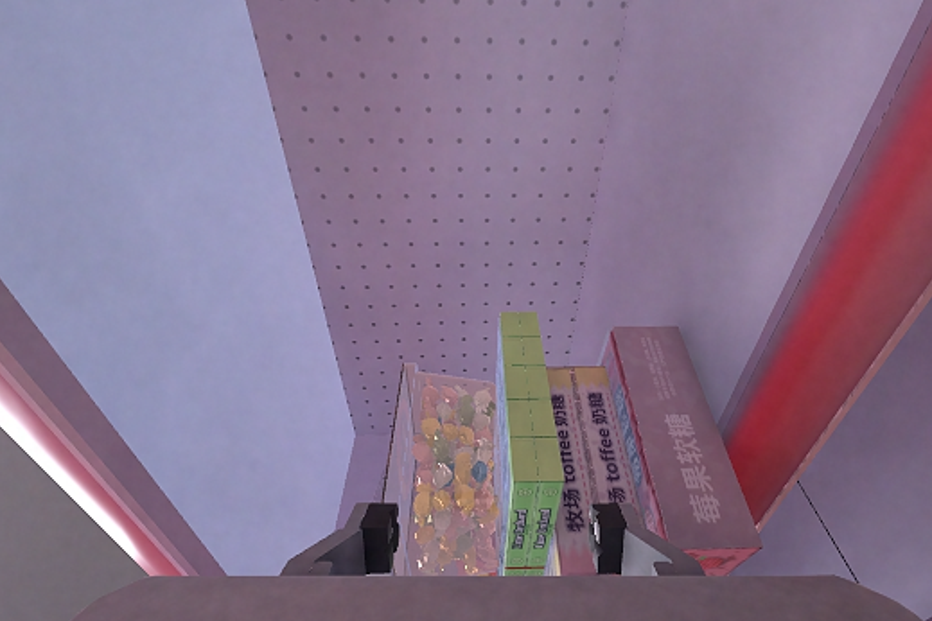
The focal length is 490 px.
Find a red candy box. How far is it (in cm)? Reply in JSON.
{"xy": [676, 480], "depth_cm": 21.5}
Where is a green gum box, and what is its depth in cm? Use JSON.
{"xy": [532, 526], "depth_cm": 20.9}
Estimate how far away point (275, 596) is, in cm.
11.9
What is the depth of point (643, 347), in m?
0.27
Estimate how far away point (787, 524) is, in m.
0.65
